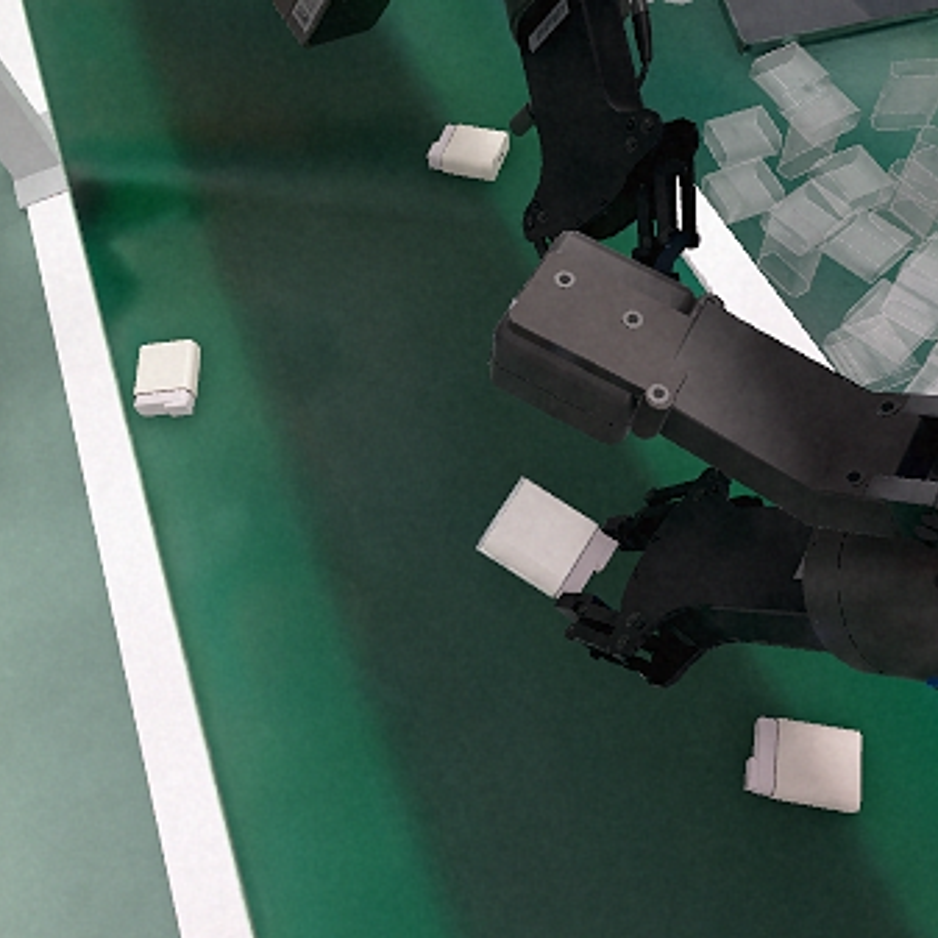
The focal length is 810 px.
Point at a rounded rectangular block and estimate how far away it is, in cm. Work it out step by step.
Pixel: (519, 533)
Edge pixels: (498, 512), (575, 561)
Size in the image = sqrt((575 - 498)^2 + (561 - 512)^2) = 91 px
Actual size ≈ 4.3 cm
Distance from the camera = focal length * actual size / size in the image = 810 * 4.3 / 91 = 38.3 cm
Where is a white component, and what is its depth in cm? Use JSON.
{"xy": [602, 544], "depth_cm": 37.9}
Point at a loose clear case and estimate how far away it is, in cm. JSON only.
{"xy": [733, 201], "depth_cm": 56.3}
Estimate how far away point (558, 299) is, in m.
0.200
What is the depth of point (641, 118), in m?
0.325
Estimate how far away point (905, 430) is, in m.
0.186
